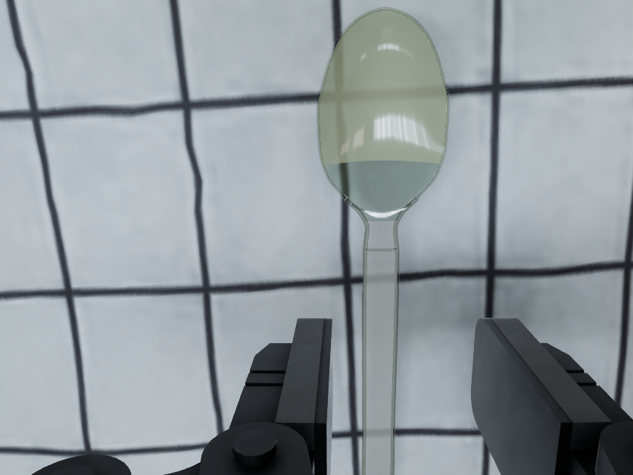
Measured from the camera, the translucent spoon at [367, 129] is 0.126 metres away.
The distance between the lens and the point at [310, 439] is 0.067 metres.
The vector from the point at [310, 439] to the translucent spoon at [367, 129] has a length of 0.080 metres.
